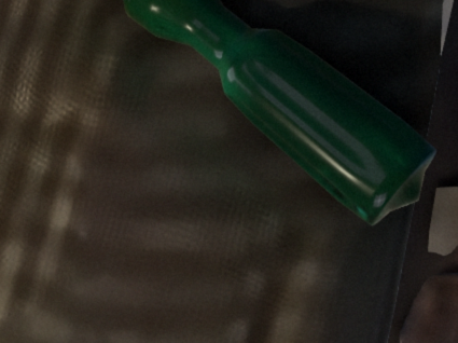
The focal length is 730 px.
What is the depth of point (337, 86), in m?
0.161
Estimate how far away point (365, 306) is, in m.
0.177
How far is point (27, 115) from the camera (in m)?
0.203
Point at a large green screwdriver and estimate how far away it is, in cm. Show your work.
Location: (281, 85)
Edges: (236, 106), (292, 40)
Apparent size = √((292 − 236)² + (106 − 40)²) = 87 px
True size ≈ 2.0 cm
Depth = focal length × true size / apparent size = 730 × 2.0 / 87 = 16.8 cm
